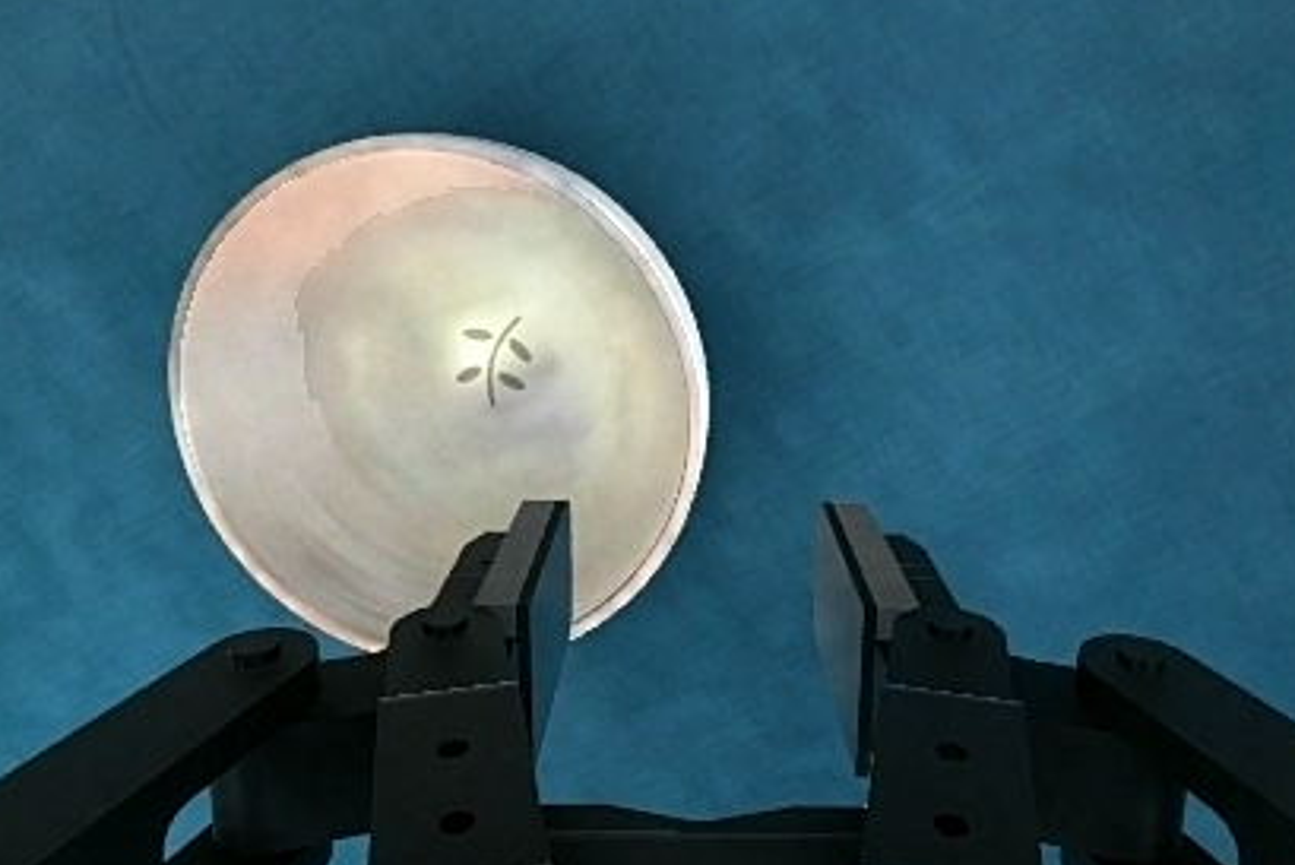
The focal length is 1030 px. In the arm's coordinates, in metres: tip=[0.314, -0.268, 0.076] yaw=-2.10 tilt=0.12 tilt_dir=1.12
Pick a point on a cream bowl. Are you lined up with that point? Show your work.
Cream bowl: pixel (356, 324)
Where the gripper would land: (744, 376)
Offset right in the image ~ -0.096 m
Offset up in the image ~ 0.012 m
Image right, in the arm's axes = (cos(yaw), sin(yaw)) = (cos(-2.10), sin(-2.10)) = (-0.505, -0.863)
Image up, in the arm's axes = (-sin(yaw), cos(yaw)) = (0.863, -0.505)
Move = offset right * image right + offset up * image up = -0.096 * (-0.505, -0.863) + 0.012 * (0.863, -0.505) = (0.059, 0.077) m
New position = tip + move = (0.314, -0.268) + (0.059, 0.077) = (0.373, -0.191) m
Distance to move = sqrt(0.059**2 + 0.077**2) = 0.097 m
Lined up (within 0.02 m)? 0.097 >= 0.02, so no
